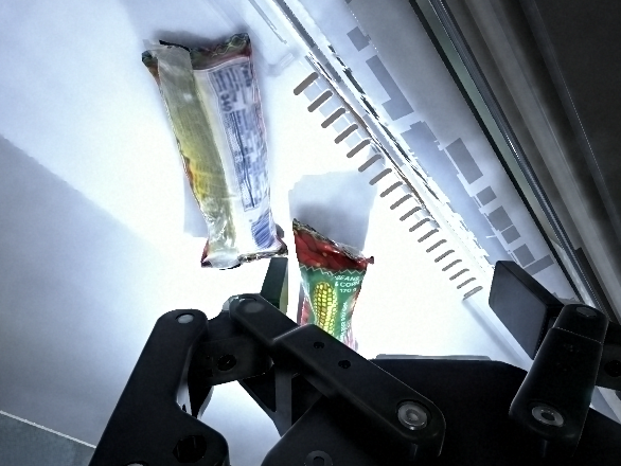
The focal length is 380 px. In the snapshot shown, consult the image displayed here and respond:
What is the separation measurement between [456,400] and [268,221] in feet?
0.756

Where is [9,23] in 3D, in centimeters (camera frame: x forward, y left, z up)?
(23.0, 18.0, 12.5)

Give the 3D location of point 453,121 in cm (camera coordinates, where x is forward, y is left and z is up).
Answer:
(16.4, -6.2, 4.8)

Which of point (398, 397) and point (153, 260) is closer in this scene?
point (398, 397)

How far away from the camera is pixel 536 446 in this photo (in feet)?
0.229

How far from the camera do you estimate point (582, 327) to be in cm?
10.6

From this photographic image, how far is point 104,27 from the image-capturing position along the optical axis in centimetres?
23.6

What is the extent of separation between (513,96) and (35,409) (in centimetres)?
52.5

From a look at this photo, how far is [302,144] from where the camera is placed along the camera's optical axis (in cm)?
29.2

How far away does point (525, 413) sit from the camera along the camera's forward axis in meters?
0.073

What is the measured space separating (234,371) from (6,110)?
0.846 feet

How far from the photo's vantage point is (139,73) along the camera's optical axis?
9.91 inches

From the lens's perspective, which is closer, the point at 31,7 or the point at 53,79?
the point at 31,7

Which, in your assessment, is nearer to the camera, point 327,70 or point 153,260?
point 327,70

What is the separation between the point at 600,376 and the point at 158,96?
276 millimetres

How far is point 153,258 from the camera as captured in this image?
32.9cm

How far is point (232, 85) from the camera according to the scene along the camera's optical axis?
23.4 centimetres
